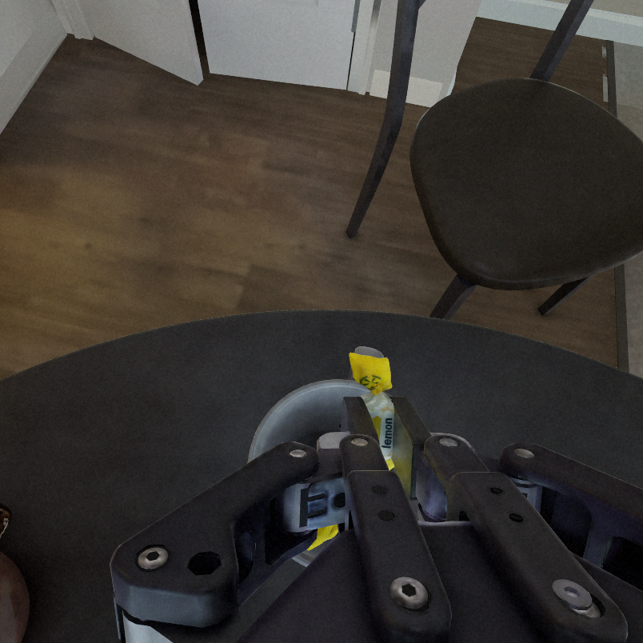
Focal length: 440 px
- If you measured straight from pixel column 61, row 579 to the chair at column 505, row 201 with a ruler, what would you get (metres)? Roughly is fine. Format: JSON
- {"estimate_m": 0.8}
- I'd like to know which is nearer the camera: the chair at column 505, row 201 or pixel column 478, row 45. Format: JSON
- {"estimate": "chair at column 505, row 201"}
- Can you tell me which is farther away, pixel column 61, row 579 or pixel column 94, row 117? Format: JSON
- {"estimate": "pixel column 94, row 117"}
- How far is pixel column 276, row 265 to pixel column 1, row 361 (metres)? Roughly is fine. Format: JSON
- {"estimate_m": 0.7}
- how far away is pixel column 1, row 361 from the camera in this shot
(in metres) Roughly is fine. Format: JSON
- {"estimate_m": 1.1}
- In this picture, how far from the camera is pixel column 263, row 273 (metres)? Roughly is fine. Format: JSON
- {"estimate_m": 1.2}
